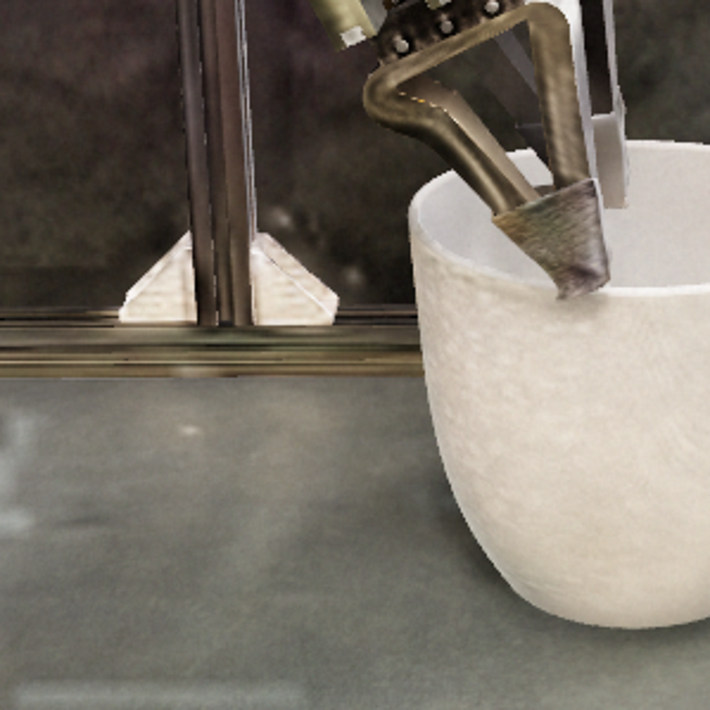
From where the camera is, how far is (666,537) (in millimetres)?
739

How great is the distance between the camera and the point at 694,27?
928 millimetres

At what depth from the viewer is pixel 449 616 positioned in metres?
0.78

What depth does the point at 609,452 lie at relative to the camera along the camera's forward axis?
2.381 feet

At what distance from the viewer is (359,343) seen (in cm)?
94.1

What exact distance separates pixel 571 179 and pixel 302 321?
280 mm

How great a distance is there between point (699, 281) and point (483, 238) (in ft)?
0.22

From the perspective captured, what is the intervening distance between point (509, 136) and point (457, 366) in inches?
8.52

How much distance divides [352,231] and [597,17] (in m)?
0.25

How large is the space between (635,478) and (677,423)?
0.063 ft

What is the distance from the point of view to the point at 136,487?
0.87 m

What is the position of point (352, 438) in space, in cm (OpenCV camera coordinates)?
(-0.1, 2.7, 89.9)

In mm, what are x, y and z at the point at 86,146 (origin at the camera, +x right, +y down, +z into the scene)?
(-93, -72, 966)

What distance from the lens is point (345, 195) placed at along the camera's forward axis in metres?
0.96

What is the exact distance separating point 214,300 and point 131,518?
0.12 meters

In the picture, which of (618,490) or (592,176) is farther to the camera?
(618,490)

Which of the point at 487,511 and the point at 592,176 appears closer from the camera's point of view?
the point at 592,176

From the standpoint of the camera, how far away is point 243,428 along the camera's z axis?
91.0cm

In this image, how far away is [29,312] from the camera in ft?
3.16

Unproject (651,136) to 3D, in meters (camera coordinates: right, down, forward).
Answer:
(0.101, -0.074, 0.942)
